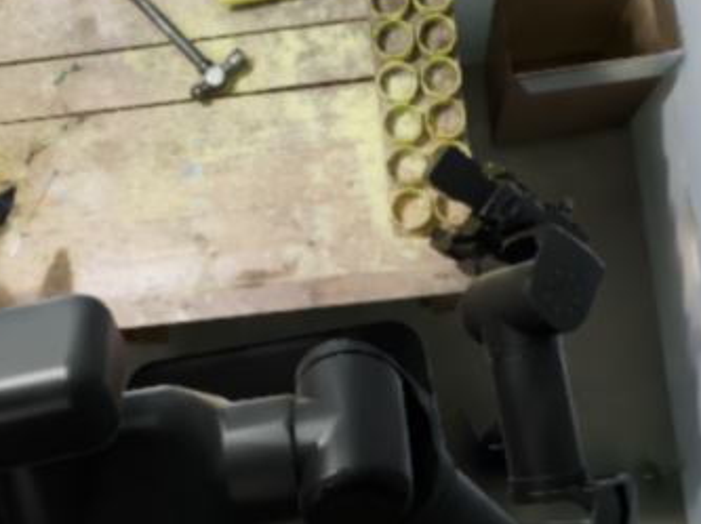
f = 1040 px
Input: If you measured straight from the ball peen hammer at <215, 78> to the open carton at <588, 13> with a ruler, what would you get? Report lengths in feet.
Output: I'd say 3.1 ft.
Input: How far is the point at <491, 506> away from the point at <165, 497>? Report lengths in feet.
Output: Around 0.9 ft, point to point.
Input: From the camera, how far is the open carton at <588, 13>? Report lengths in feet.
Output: Depth: 6.6 ft.
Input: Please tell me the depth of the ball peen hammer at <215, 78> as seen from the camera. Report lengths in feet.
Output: The camera is 4.5 ft from the ball peen hammer at <215, 78>.
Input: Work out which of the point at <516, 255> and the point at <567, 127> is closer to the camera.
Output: The nearer one is the point at <516, 255>.
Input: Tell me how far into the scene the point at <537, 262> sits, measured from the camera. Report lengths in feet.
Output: Maybe 3.3 ft.
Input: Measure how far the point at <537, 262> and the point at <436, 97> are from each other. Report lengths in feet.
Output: Just about 1.4 ft.
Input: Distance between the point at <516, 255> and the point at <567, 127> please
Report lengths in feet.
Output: Around 3.8 ft.
